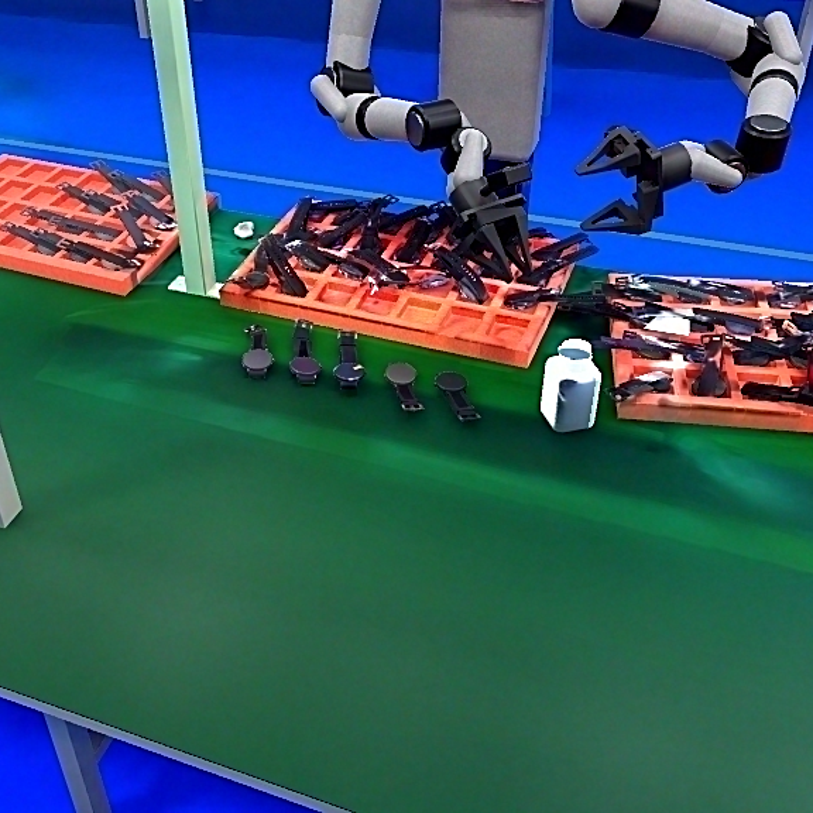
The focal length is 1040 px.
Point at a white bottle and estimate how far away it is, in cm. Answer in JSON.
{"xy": [562, 411], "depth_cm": 136.3}
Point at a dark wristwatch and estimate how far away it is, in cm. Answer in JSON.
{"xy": [349, 381], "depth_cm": 146.9}
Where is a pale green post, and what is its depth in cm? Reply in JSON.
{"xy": [170, 14], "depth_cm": 141.9}
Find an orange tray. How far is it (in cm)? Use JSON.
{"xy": [7, 205], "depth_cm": 193.5}
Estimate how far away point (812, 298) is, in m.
1.545
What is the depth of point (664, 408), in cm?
138.2
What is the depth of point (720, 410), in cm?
136.6
